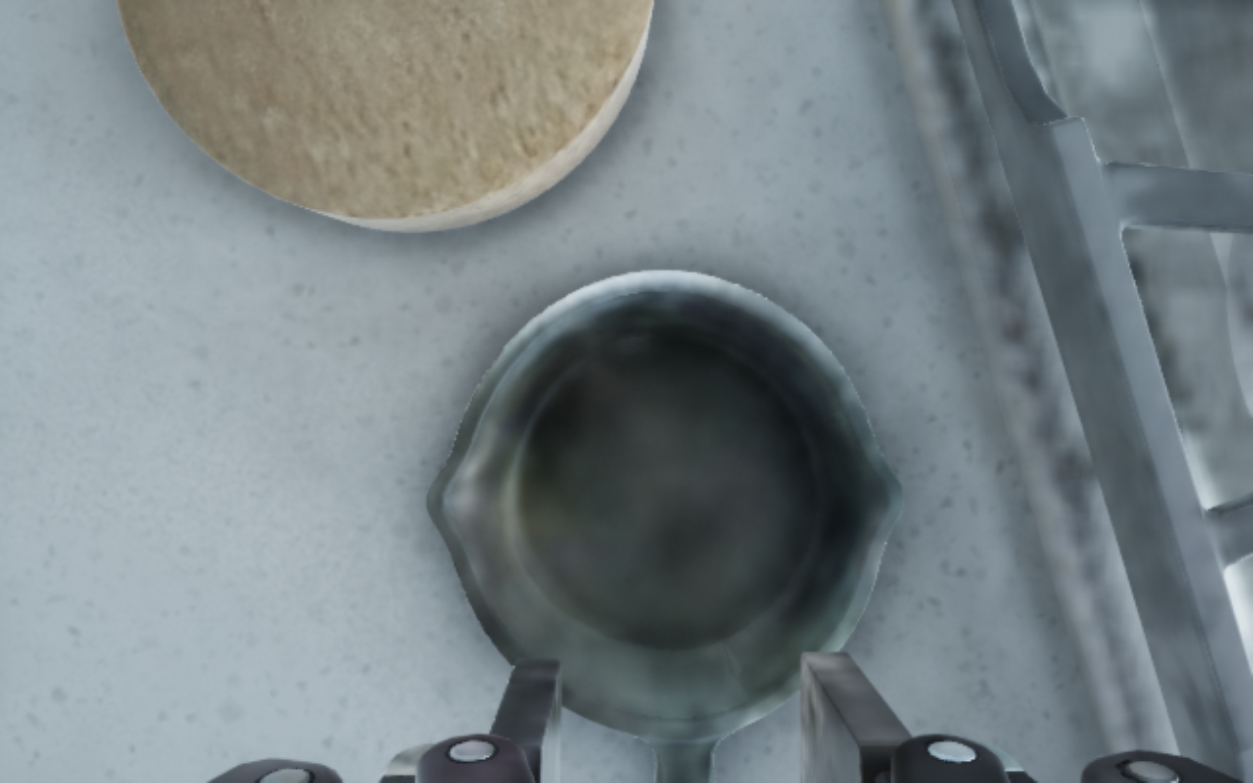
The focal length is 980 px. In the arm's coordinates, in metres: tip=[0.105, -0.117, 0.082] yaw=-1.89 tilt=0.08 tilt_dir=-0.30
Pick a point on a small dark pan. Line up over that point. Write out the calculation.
Small dark pan: pixel (696, 584)
Going straight down, the gripper lands at: (668, 615)
Error right in the picture ≈ 0.006 m
Error up in the picture ≈ 0.007 m
Picture right, in the arm's axes = (cos(yaw), sin(yaw)) = (cos(-1.89), sin(-1.89)) = (-0.314, -0.949)
Picture up, in the arm's axes = (-sin(yaw), cos(yaw)) = (0.949, -0.314)
Move = error right × picture right + error up × picture up = 0.006 × (-0.314, -0.949) + 0.007 × (0.949, -0.314) = (0.005, -0.008) m
Target = tip + move = (0.105, -0.117) + (0.005, -0.008) = (0.110, -0.125) m
Length of the move = √(0.005² + (-0.008)²) = 0.009 m
Already lined up (within 0.02 m)? 0.009 < 0.02, so yes
